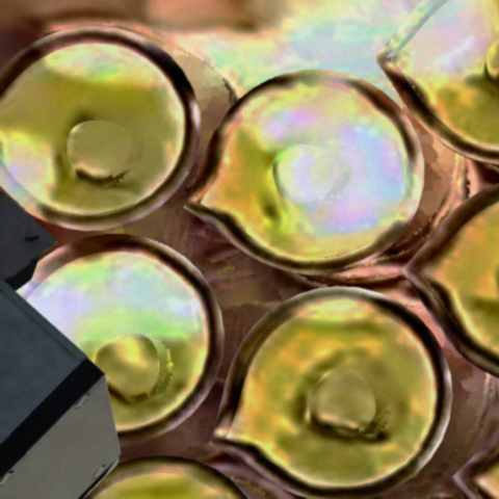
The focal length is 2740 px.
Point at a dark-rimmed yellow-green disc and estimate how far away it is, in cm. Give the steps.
Location: (68, 152)
Edges: (100, 26), (100, 230)
Size in the image = 230 - 26 = 204 px
Real size ~ 6.9 cm
Distance from the camera = focal length * real size / size in the image = 2740 * 6.9 / 204 = 92.7 cm
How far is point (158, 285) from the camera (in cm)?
86.8
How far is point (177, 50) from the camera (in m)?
0.913
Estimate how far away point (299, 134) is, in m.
0.885
